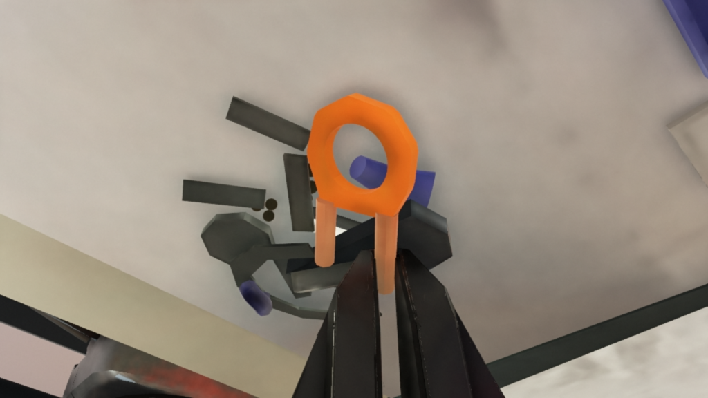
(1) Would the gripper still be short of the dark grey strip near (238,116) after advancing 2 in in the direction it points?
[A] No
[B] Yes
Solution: A
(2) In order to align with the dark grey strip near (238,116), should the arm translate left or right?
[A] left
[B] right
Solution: A
